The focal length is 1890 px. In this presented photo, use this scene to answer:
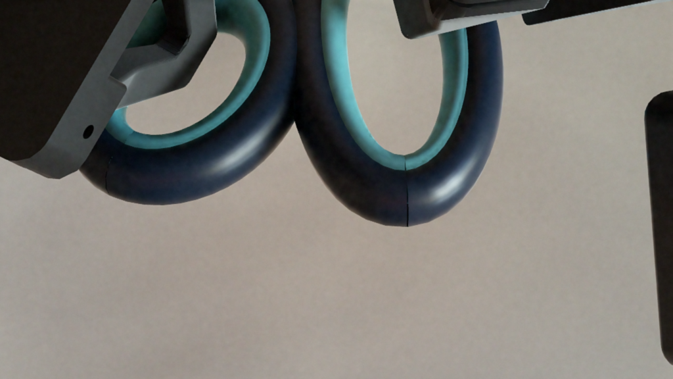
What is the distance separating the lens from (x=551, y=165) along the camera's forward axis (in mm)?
653

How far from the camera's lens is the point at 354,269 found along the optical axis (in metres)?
0.629

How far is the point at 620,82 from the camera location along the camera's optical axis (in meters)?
0.676

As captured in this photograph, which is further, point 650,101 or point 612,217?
point 612,217

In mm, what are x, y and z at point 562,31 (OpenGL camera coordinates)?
(83, 58, -690)

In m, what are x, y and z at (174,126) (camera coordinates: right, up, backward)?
(-0.057, 0.022, -0.660)

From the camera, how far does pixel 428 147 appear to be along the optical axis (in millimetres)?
369

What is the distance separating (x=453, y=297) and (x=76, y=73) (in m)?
0.348

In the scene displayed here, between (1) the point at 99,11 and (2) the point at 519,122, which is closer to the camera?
(1) the point at 99,11

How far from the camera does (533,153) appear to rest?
0.656m

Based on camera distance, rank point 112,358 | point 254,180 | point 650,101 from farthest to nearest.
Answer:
point 254,180 → point 112,358 → point 650,101

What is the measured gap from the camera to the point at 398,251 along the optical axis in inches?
24.92

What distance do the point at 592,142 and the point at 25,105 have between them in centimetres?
39.5

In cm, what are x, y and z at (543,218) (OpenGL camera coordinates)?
(7.0, -1.0, -64.1)

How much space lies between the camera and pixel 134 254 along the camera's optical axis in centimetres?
63.2

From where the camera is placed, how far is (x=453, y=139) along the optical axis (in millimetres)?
370

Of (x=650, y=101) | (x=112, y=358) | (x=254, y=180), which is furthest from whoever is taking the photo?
(x=254, y=180)

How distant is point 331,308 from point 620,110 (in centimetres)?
13.1

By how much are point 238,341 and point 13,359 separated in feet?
0.239

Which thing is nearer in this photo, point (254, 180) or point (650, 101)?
point (650, 101)

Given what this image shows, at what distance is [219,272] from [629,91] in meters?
0.163

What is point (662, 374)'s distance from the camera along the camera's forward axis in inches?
23.83
